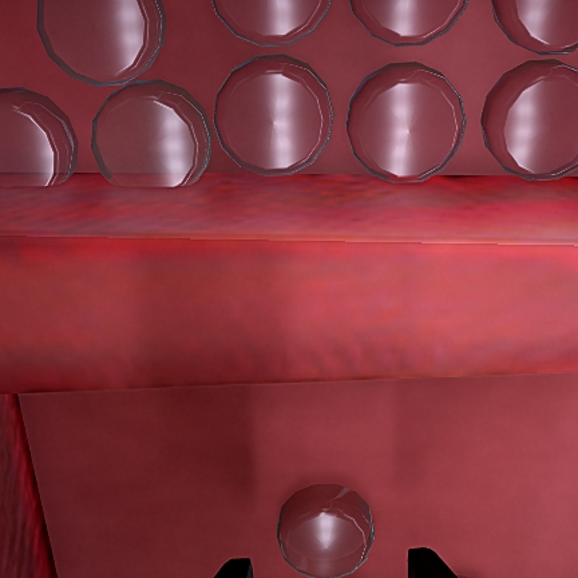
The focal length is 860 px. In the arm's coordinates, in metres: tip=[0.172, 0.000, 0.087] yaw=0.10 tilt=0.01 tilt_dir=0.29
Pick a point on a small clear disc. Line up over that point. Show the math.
Small clear disc: pixel (305, 531)
Going straight down, the gripper lands at: (328, 533)
Gap right in the image ≈ -0.003 m
Gap up in the image ≈ 0.000 m
Image right, in the arm's axes = (cos(yaw), sin(yaw)) = (cos(0.10), sin(0.10)) = (0.995, 0.100)
Image up, in the arm's axes = (-sin(yaw), cos(yaw)) = (-0.100, 0.995)
Move = gap right × image right + gap up × image up = -0.003 × (0.995, 0.100) + 0.000 × (-0.100, 0.995) = (-0.003, 0.000) m
New position = tip + move = (0.172, 0.000) + (-0.003, 0.000) = (0.169, 0.000) m
Length of the move = √((-0.003)² + 0.000²) = 0.003 m
Lined up to begin with (within 0.02 m)? 0.003 < 0.02, so yes
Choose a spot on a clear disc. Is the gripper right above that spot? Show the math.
Clear disc: pixel (27, 137)
Going straight down, the gripper lands at: (328, 533)
Gap right in the image ≈ -0.032 m
Gap up in the image ≈ 0.060 m
Image right, in the arm's axes = (cos(yaw), sin(yaw)) = (cos(0.10), sin(0.10)) = (0.995, 0.100)
Image up, in the arm's axes = (-sin(yaw), cos(yaw)) = (-0.100, 0.995)
Move = gap right × image right + gap up × image up = -0.032 × (0.995, 0.100) + 0.060 × (-0.100, 0.995) = (-0.038, 0.056) m
New position = tip + move = (0.172, 0.000) + (-0.038, 0.056) = (0.134, 0.056) m
Length of the move = √((-0.038)² + 0.056²) = 0.068 m
Lined up (within 0.02 m)? 0.068 ≥ 0.02, so no
